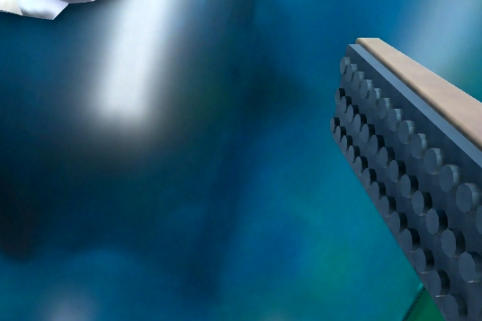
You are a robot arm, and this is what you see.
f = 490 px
[request] What's the sideways correction so the jaws line up with the spot at 221,247? Answer in a sentence.
[reply] The lateral shift required before the jaws line up with the spot at 221,247 is 0.8 inches right.
[request] In the wrist camera, up or down from the end effector centerline, how far is the spot at 221,247? Answer in a sentence.
[reply] For the arm to point straight at the spot at 221,247, its up/down shift in the gripper's own frame is 3.5 inches down.
[request] need to line the fingers up with the spot at 226,84, which way, left or right? Answer in a sentence.
[reply] The spot at 226,84 is positioned to the gripper's right.
[request] From the tips of the fingers, how far forward along the approach axis is the spot at 226,84? Answer in a sentence.
[reply] Counting only the direction the gripper points, the spot at 226,84 is ahead of the jaw tips by 2.2 inches.
[request] Determine the axial distance between the fingertips and the spot at 221,247. Answer in a sentence.
[reply] Measured along the approach axis, the fingertips are short of the spot at 221,247 by 2.1 inches.
